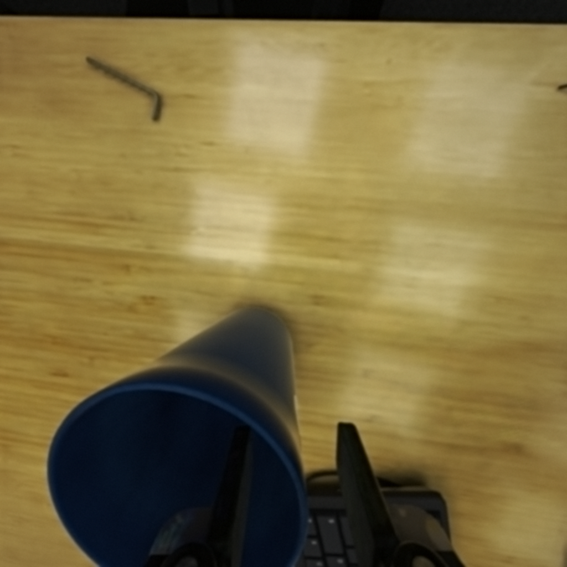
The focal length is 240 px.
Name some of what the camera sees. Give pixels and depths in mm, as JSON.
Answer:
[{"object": "hex key", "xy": [116, 75], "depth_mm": 161}]

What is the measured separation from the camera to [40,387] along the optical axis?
0.730 ft

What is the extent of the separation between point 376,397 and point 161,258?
202 millimetres

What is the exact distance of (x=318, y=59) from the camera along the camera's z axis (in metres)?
0.15

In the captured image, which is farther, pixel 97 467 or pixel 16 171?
pixel 16 171

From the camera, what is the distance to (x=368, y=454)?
7.91 inches

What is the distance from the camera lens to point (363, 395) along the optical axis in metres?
0.19

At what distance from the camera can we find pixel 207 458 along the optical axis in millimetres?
128

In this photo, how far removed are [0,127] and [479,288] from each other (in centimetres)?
37.1

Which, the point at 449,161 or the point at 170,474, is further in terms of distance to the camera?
the point at 449,161

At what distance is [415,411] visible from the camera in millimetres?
189

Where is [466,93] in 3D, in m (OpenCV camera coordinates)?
(0.112, -0.117, 0.146)

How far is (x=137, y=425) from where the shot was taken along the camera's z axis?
11.1 centimetres

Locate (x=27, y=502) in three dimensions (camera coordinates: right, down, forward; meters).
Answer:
(-0.273, 0.234, 0.254)

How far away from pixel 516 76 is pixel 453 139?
4.5 cm

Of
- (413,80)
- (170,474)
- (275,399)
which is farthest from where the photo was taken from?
(413,80)

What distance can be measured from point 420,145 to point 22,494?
1.611 feet

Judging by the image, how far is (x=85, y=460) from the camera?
8.8cm
